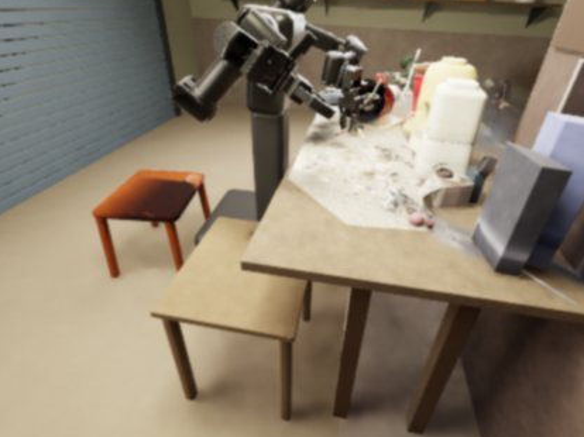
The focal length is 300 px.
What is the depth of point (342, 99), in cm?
125.5
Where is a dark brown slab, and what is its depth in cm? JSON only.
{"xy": [573, 100], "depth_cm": 60.7}
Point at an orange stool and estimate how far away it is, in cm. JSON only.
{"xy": [155, 199], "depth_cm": 142.4}
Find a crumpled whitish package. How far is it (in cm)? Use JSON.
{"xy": [447, 191], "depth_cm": 84.3}
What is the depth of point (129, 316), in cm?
133.1
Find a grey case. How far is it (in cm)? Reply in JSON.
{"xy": [522, 207], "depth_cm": 58.3}
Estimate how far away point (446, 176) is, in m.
0.877
